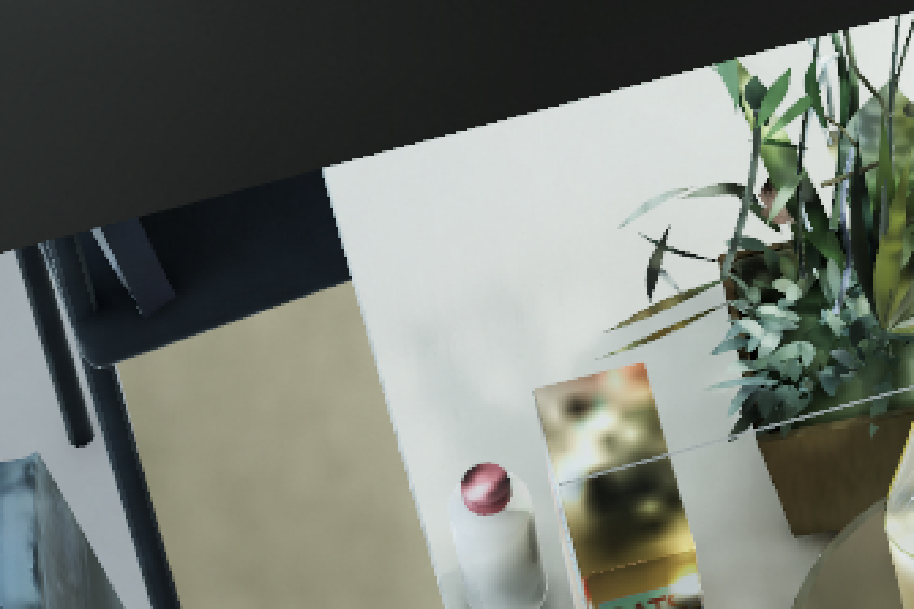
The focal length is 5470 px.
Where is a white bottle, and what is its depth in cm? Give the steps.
Location: (489, 509)
Endpoints: (455, 546), (537, 530)
Apparent span = sqrt((537 - 455)^2 + (546 - 530)^2) = 84 px
Real span ≈ 4.9 cm
Distance from the camera = focal length * real span / apparent span = 5470 * 4.9 / 84 = 319.1 cm
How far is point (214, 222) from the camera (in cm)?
381.4
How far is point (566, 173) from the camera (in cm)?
351.9
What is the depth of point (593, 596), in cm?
308.6
